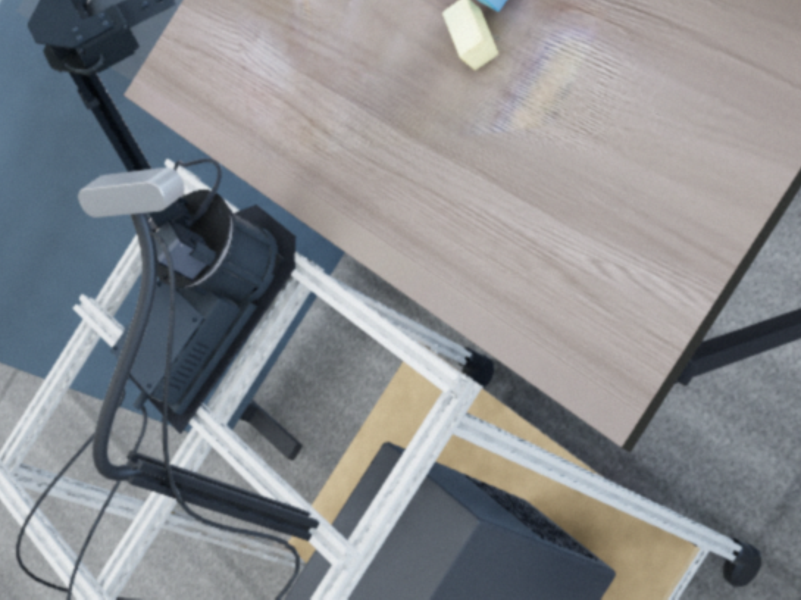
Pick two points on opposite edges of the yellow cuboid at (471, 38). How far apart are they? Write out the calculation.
Physical span ~ 6.7 cm
Edges: (457, 1), (482, 64)
Apparent span = sqrt((482 - 457)**2 + (64 - 1)**2) = 68 px
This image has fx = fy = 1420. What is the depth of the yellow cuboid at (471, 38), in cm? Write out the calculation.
Distance from the camera = focal length * physical span / apparent span = 1420 * 6.7 / 68 = 139.9 cm
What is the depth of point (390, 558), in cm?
149.8
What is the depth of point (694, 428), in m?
1.85
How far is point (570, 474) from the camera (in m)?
1.41
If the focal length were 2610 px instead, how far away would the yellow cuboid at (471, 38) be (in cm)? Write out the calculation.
Distance from the camera = focal length * physical span / apparent span = 2610 * 6.7 / 68 = 257.2 cm
